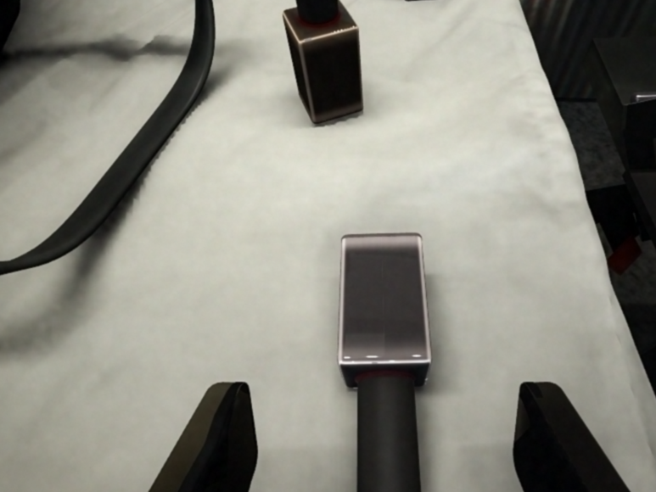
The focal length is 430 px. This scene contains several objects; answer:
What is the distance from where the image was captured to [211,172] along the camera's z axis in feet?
0.649

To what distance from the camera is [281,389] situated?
14.4cm

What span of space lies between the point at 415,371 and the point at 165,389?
0.084 metres

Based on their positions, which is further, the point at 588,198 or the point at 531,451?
the point at 588,198

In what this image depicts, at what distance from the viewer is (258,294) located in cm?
16.4

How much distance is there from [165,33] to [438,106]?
16.7cm

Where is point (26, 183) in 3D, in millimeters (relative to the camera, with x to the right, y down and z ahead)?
(-136, -29, 210)

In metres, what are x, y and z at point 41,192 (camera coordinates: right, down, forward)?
(-0.129, -0.025, 0.208)

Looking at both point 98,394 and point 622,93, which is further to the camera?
point 622,93

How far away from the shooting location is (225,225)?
18.2 centimetres

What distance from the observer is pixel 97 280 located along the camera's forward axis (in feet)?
0.582

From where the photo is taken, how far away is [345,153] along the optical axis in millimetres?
194

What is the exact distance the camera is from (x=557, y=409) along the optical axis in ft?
0.234

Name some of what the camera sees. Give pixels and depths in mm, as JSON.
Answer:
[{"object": "nail polish bottle", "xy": [386, 343], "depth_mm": 119}, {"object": "black strap", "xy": [48, 248], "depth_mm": 162}]

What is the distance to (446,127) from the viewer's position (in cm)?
19.4

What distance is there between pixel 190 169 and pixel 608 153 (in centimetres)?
132.1

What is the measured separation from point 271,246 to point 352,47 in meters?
0.091

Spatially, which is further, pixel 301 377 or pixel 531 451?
pixel 301 377
